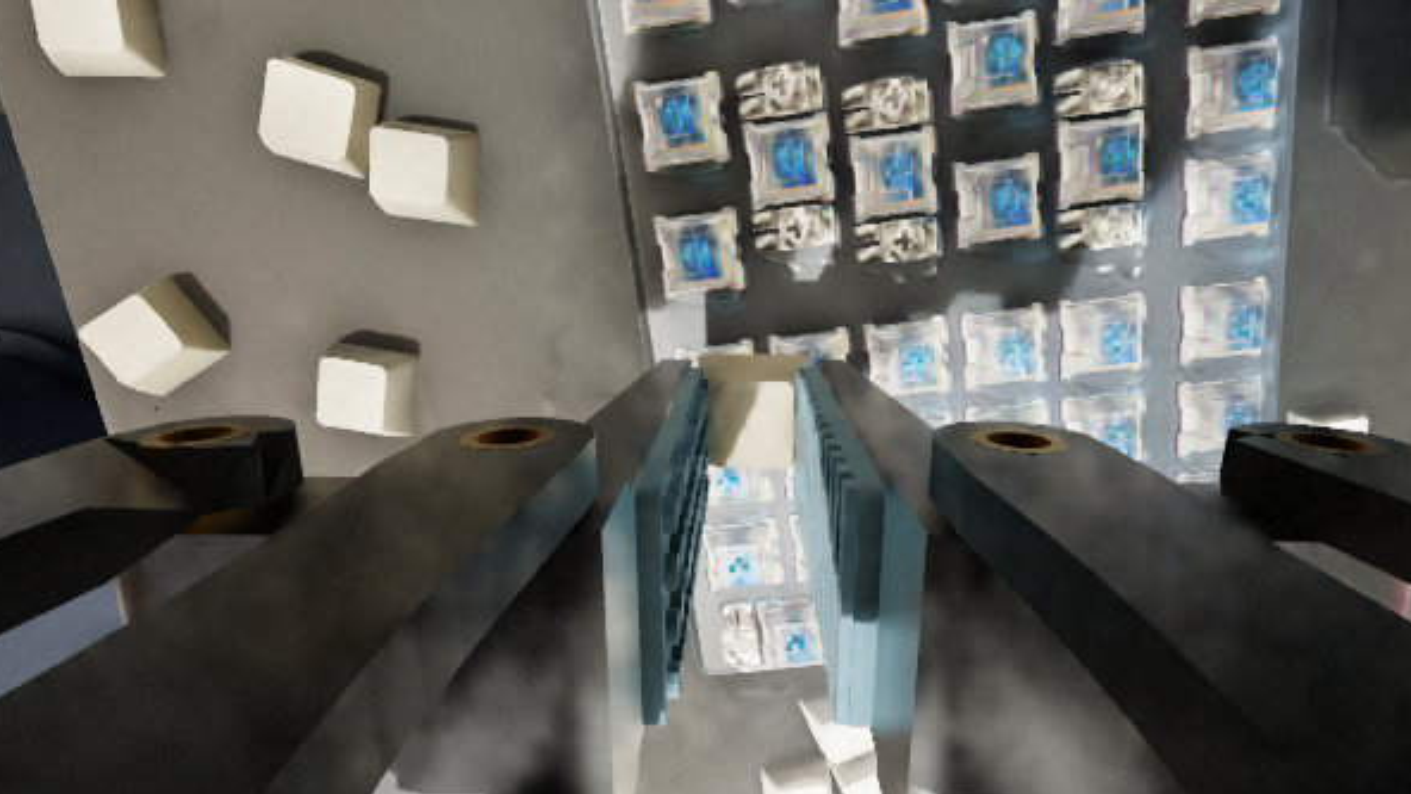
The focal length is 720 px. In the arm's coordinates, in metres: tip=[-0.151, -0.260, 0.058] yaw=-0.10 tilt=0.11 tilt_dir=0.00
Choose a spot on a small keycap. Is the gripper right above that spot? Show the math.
Small keycap: pixel (170, 339)
Where the gripper would land: (734, 399)
Offset right in the picture ≈ -0.110 m
Offset up in the picture ≈ 0.010 m
Picture right, in the arm's axes = (cos(yaw), sin(yaw)) = (cos(-0.10), sin(-0.10)) = (0.995, -0.100)
Picture up, in the arm's axes = (-sin(yaw), cos(yaw)) = (0.100, 0.995)
Move = offset right × picture right + offset up × picture up = -0.110 × (0.995, -0.100) + 0.010 × (0.100, 0.995) = (-0.108, 0.021) m
Target = tip + move = (-0.151, -0.260) + (-0.108, 0.021) = (-0.259, -0.239) m
Length of the move = √((-0.108)² + 0.021²) = 0.110 m
Lined up (within 0.02 m)? 0.110 ≥ 0.02, so no
